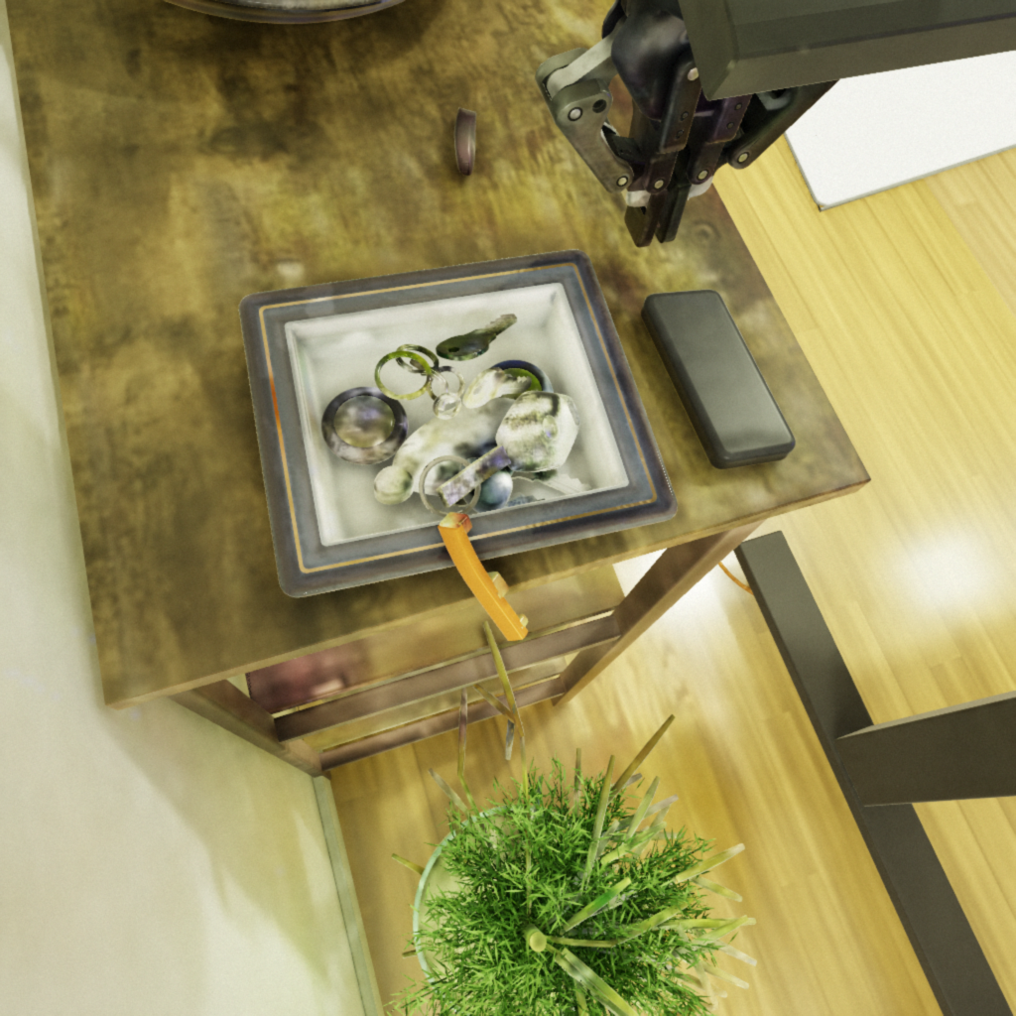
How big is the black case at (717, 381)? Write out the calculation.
True size ≈ 9.6 cm
Endpoints: (672, 291), (759, 464)
Size in the image = √((759 − 672)² + (464 − 291)²) = 194 px
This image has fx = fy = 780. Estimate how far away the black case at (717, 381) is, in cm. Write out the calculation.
Depth = focal length × true size ÷ size in the image = 780 × 9.6 ÷ 194 = 38.6 cm
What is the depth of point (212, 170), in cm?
40.6
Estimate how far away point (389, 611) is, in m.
0.33
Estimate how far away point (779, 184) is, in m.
1.49
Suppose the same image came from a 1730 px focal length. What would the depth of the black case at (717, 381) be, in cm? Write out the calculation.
Depth = focal length × true size ÷ size in the image = 1730 × 9.6 ÷ 194 = 85.6 cm
